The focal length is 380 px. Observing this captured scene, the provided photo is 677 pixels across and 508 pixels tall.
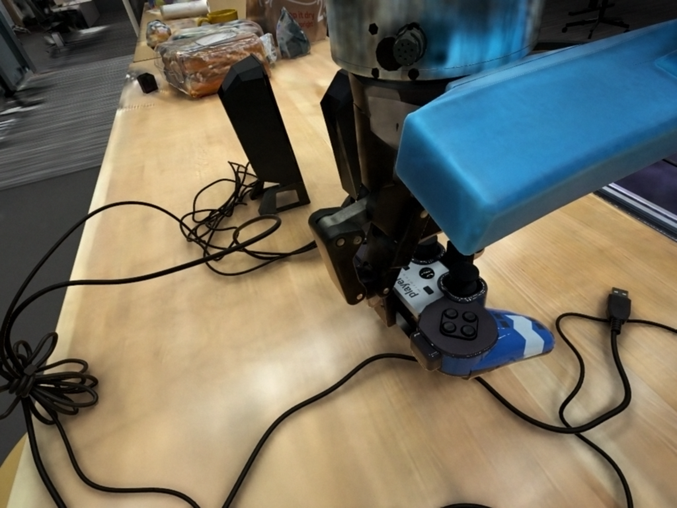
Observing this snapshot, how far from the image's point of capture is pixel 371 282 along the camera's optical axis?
0.234 metres

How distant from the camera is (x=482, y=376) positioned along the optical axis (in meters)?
0.289

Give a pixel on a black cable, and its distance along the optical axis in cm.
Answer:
[606,415], 24.7 cm

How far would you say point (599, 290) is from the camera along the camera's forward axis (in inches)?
13.33

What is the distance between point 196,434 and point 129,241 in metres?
0.285

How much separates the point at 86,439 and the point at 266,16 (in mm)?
1129

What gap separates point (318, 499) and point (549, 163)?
237 mm

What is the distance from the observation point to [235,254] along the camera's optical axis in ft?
1.399

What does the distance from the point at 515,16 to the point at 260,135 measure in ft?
1.061

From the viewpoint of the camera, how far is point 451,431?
261 millimetres

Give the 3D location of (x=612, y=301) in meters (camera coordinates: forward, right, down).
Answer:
(0.317, 0.230, 0.040)

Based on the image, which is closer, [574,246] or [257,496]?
[257,496]

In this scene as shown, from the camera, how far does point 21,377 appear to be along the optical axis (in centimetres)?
27.3

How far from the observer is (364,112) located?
0.563 feet

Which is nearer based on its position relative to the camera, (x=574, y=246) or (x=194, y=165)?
(x=574, y=246)

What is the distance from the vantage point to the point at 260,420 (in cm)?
28.0

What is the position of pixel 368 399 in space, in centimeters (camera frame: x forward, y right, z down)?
(28.4, 2.3, 10.9)

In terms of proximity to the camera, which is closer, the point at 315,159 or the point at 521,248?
the point at 521,248
